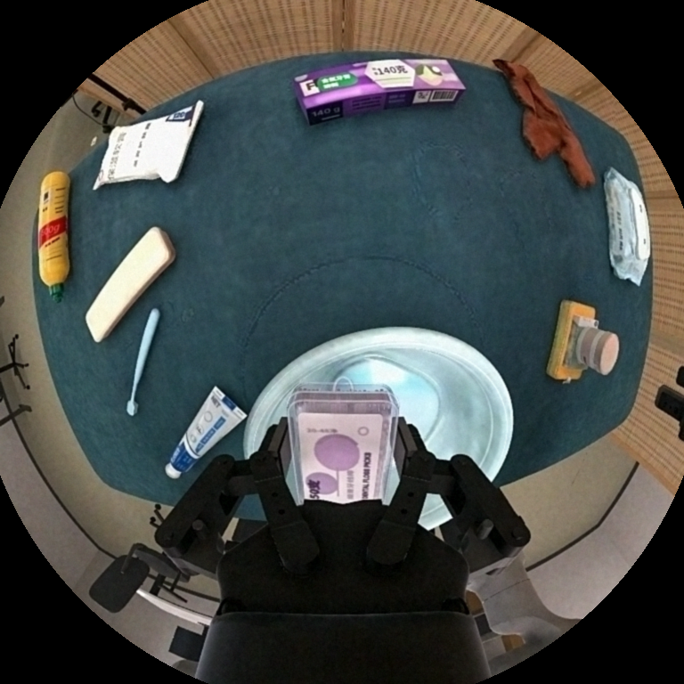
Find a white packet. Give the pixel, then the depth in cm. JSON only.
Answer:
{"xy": [151, 151], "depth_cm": 18.5}

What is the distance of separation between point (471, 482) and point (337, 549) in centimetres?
6.3

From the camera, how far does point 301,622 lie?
0.026 metres

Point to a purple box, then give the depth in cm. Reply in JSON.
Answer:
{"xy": [403, 78], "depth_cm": 16.2}

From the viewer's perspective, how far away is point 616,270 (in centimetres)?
23.1

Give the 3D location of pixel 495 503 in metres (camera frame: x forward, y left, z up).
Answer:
(0.073, -0.061, -0.064)

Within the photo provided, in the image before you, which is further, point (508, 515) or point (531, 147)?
point (531, 147)

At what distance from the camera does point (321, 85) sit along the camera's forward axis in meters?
0.166

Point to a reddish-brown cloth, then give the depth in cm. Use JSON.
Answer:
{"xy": [535, 132], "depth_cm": 18.4}

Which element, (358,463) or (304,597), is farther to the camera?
(358,463)

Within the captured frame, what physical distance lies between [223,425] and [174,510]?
0.771 feet

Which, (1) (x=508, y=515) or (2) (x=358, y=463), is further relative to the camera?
(2) (x=358, y=463)

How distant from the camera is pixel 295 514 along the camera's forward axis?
72 millimetres

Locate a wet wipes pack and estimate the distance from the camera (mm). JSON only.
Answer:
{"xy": [614, 261], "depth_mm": 230}

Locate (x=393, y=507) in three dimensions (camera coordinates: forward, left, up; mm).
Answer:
(75, -18, -59)

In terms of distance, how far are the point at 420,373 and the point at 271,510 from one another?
0.243 meters

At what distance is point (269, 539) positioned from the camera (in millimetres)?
66

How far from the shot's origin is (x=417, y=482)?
0.284ft

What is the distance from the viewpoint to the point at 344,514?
79 millimetres

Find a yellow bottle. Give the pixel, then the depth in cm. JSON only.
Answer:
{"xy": [64, 272], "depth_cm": 22.3}

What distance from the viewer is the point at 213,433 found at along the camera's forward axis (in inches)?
11.12

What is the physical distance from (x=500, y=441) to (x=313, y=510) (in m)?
0.212
